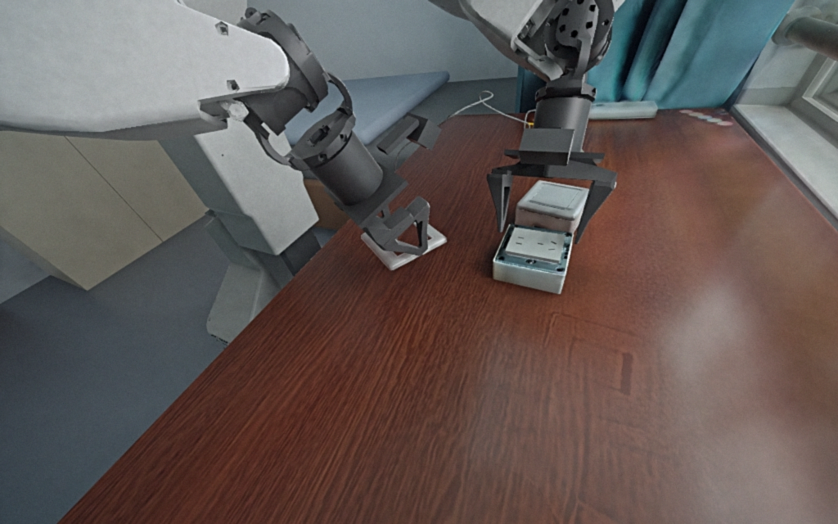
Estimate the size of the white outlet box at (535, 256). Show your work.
True size ≈ 8.6 cm
Edges: (498, 248), (567, 264)
Size in pixels = sqrt((567 - 498)^2 + (264 - 248)^2) = 71 px
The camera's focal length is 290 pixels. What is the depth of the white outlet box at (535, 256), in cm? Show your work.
Depth = focal length * true size / size in pixels = 290 * 8.6 / 71 = 35.1 cm
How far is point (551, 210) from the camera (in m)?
0.427
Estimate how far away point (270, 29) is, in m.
0.195
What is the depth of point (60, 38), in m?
0.154
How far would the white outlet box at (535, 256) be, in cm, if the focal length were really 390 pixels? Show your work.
Depth = focal length * true size / size in pixels = 390 * 8.6 / 71 = 47.2 cm
